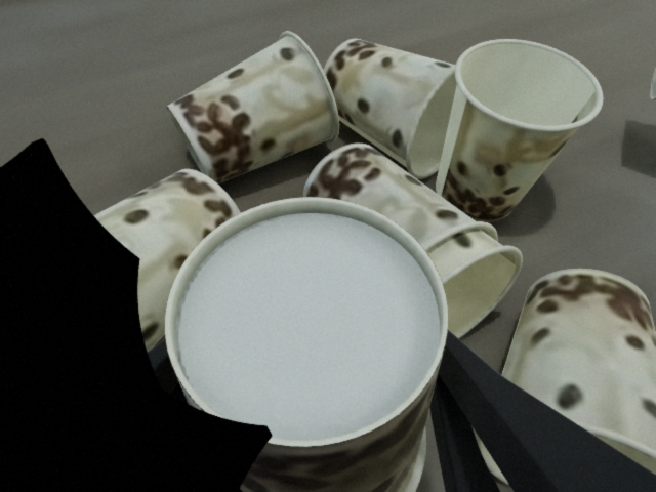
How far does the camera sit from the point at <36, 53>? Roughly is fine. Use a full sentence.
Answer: The point at <36, 53> has a depth from the camera of 38 centimeters.
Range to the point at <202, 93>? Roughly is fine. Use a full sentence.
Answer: In this image, the depth of the point at <202, 93> is roughly 27 centimeters.
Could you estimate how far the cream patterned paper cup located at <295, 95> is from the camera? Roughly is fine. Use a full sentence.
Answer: The z-distance from the camera to the cream patterned paper cup located at <295, 95> is 27 centimeters.
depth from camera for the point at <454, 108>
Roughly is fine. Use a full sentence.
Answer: Looking through the camera, the point at <454, 108> is about 26 centimeters away.
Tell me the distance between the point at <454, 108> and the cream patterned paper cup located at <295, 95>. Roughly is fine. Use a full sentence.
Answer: The distance of the point at <454, 108> from the cream patterned paper cup located at <295, 95> is about 9 centimeters.
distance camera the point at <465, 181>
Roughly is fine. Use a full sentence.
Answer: The range from the camera to the point at <465, 181> is 27 centimeters.
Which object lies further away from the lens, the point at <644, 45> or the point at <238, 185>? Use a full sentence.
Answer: Between the point at <644, 45> and the point at <238, 185>, the one lying at greater depth is the point at <644, 45>.
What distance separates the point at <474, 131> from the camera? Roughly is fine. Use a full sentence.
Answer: Looking through the camera, the point at <474, 131> is about 24 centimeters away.
